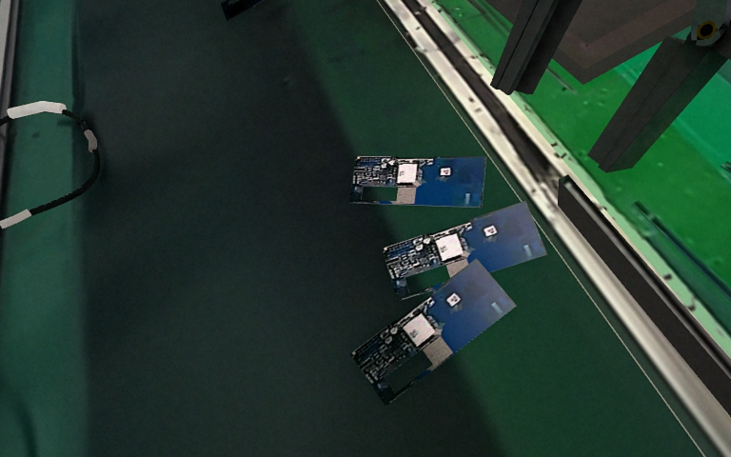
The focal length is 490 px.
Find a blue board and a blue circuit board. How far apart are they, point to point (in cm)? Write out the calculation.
Blue board: pixel (506, 247), depth ≈ 30.8 cm
Blue circuit board: pixel (441, 330), depth ≈ 29.4 cm
Gap across the image ≈ 6.6 cm
Depth gap = 30.8 - 29.4 = 1.4 cm
Total distance = sqrt(gap across the image^2 + depth gap^2) = sqrt(6.6^2 + 1.4^2) = 6.7 cm
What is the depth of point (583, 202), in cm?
27.7
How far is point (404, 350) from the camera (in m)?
0.293
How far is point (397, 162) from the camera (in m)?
0.357
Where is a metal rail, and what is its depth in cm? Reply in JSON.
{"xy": [677, 375], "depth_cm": 24.9}
